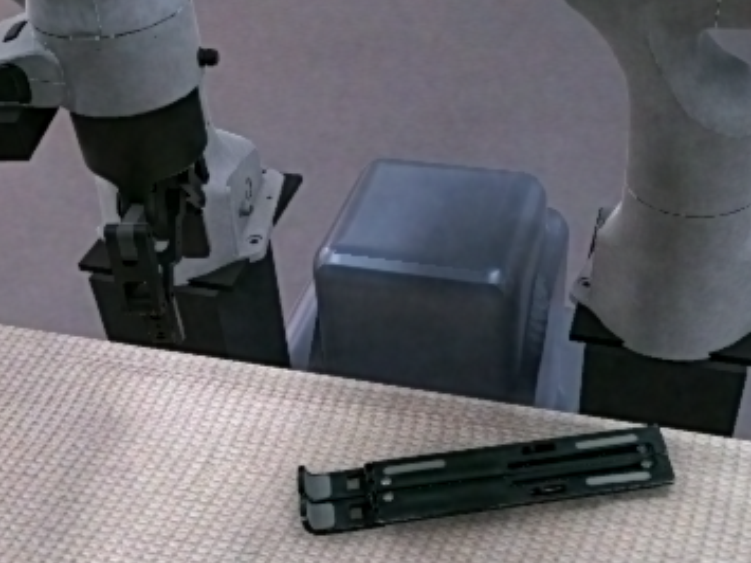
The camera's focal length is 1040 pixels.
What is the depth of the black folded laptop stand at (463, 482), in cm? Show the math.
Real size ~ 28.9 cm
Endpoints: (298, 502), (668, 459)
Size in pixels = sqrt((668 - 298)**2 + (502 - 459)**2) = 372 px
Distance = focal length * real size / size in pixels = 1040 * 28.9 / 372 = 80.8 cm
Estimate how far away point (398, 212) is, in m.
1.052
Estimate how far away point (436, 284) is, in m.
0.987
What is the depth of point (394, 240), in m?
1.017
